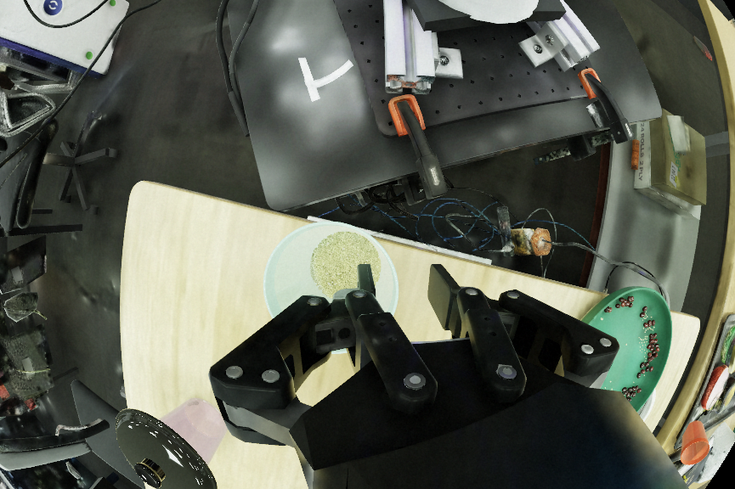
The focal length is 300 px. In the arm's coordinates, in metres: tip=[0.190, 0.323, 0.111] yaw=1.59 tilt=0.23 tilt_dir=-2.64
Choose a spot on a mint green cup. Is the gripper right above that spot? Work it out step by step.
Mint green cup: pixel (279, 267)
Going straight down, the gripper lands at: (394, 261)
Gap right in the image: about -0.072 m
Gap up in the image: about 0.004 m
Image right, in the arm's axes = (cos(yaw), sin(yaw)) = (cos(1.59), sin(1.59)) = (-0.019, 1.000)
Image up, in the arm's axes = (-sin(yaw), cos(yaw)) = (-1.000, -0.019)
Move = gap right * image right + gap up * image up = -0.072 * (-0.019, 1.000) + 0.004 * (-1.000, -0.019) = (-0.003, -0.072) m
New position = tip + move = (0.190, 0.323) + (-0.003, -0.072) = (0.187, 0.251) m
Length of the move = sqrt((-0.003)^2 + (-0.072)^2) = 0.072 m
Lined up (within 0.02 m)? 0.072 >= 0.02, so no
